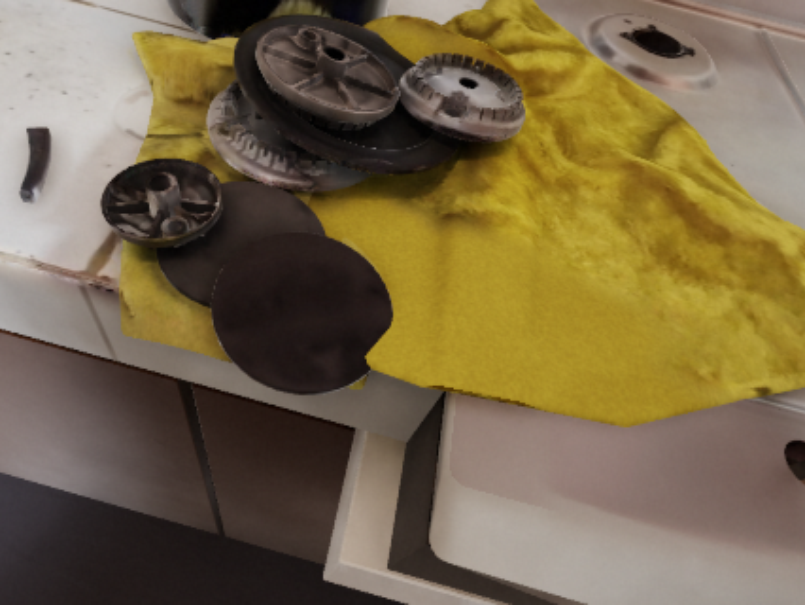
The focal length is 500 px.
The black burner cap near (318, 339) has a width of 69 millimetres.
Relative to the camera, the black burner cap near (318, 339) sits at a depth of 196 millimetres.
